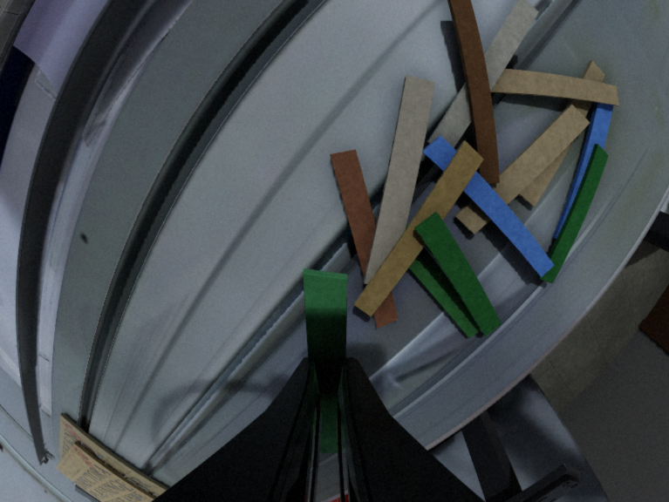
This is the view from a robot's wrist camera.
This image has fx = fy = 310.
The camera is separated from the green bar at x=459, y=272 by 12.5 centimetres.
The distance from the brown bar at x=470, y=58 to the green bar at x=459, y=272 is 9.0 centimetres.
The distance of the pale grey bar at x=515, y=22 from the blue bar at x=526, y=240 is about 10.0 centimetres.
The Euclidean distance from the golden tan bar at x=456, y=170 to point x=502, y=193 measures 2.9 centimetres.
